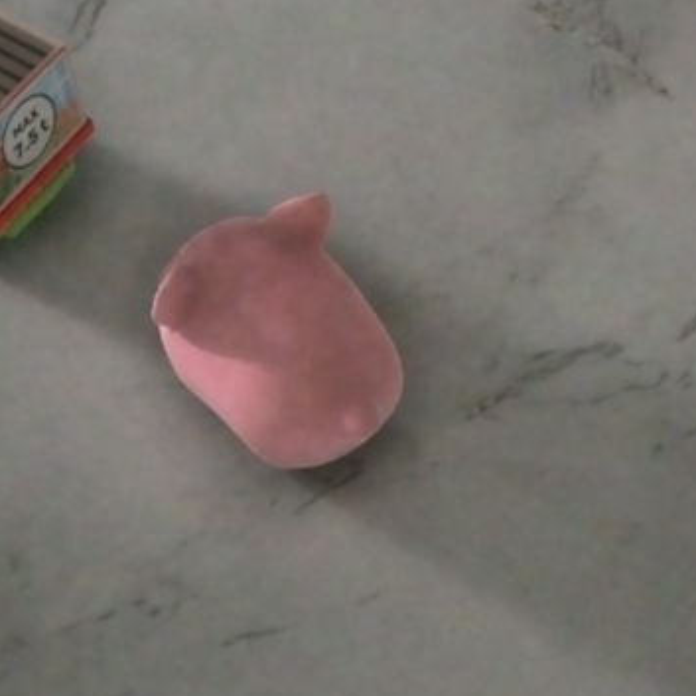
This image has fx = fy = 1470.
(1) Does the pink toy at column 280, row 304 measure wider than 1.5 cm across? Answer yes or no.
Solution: yes
